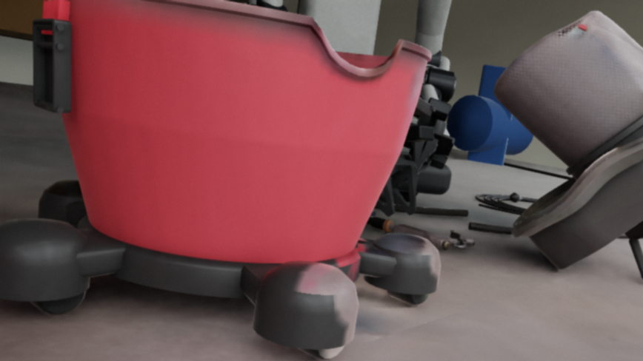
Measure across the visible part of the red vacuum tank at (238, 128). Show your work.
Actual span ~ 22.9 cm
Opposite edges: (211, 296), (259, 6)
Apparent span = sqrt((259 - 211)**2 + (296 - 6)**2) = 294 px
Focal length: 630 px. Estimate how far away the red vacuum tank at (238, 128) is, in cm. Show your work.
Depth = focal length * actual span / apparent span = 630 * 22.9 / 294 = 49.1 cm
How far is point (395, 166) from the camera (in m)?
1.046
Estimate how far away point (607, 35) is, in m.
0.886
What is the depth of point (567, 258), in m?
0.924
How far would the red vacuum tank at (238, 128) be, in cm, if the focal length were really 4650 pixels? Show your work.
Depth = focal length * actual span / apparent span = 4650 * 22.9 / 294 = 362.2 cm
